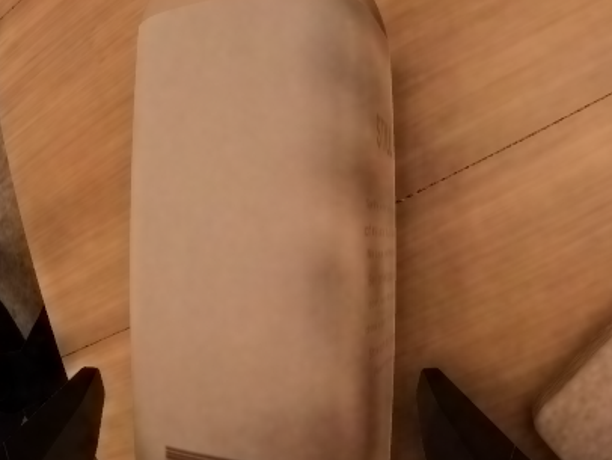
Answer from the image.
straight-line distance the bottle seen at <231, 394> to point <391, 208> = 0.06 metres.
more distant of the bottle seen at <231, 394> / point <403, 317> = Point <403, 317>.
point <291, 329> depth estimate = 0.10 metres.
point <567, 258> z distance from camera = 0.14 metres.
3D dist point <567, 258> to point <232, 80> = 0.10 metres.
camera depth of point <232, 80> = 0.11 metres.
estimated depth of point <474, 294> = 0.15 metres.
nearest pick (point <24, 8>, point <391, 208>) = Point <391, 208>.
